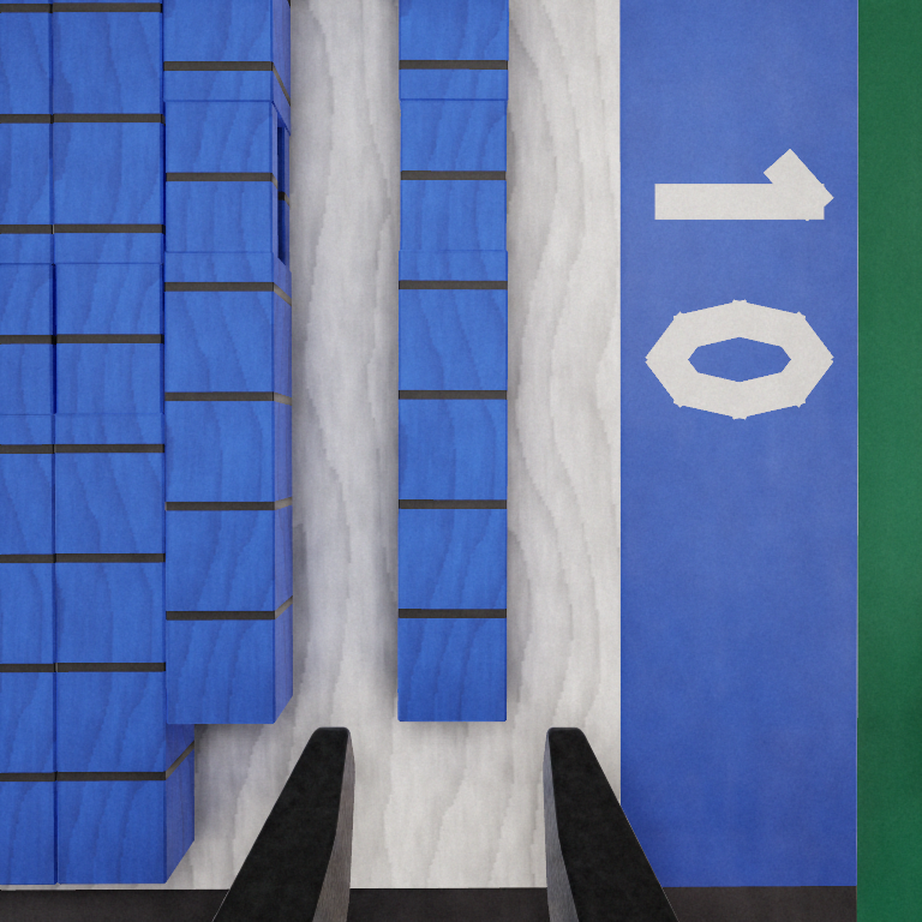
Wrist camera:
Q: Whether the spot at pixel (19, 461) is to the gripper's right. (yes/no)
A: no
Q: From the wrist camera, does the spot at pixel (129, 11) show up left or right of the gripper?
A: left
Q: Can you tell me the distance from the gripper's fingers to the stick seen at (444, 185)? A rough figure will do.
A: about 0.07 m
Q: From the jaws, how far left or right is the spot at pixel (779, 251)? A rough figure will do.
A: right by 0.05 m
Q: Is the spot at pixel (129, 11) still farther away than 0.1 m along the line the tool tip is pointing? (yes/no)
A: no
